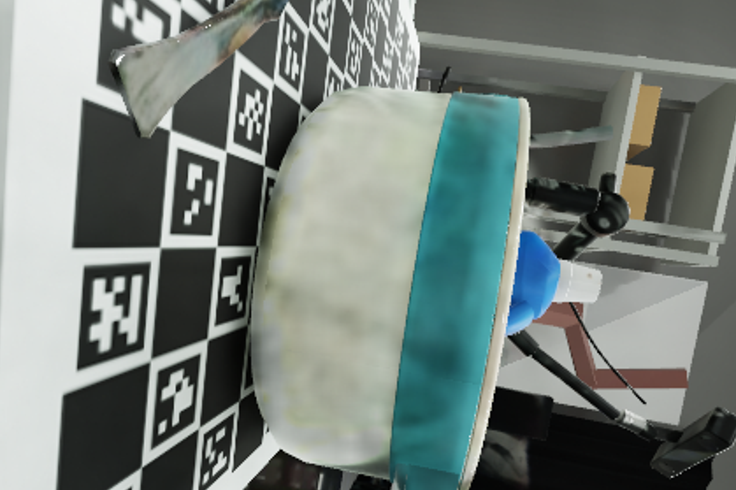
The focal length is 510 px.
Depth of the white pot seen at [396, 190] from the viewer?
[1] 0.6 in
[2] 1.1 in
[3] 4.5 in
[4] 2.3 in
3

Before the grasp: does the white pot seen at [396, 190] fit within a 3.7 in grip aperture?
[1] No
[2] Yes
2

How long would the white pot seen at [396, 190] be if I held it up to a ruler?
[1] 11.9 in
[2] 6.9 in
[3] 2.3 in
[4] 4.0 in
4

